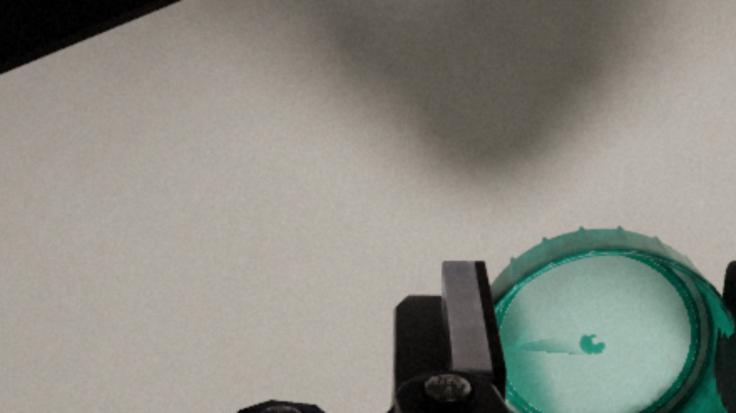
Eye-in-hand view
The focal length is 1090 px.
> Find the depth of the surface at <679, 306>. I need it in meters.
0.168m.
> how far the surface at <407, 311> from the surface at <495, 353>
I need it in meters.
0.025m.
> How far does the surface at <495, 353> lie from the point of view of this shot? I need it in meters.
0.132m.
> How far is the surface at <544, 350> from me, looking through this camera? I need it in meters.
0.172m.
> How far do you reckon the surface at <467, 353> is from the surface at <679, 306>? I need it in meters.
0.051m.
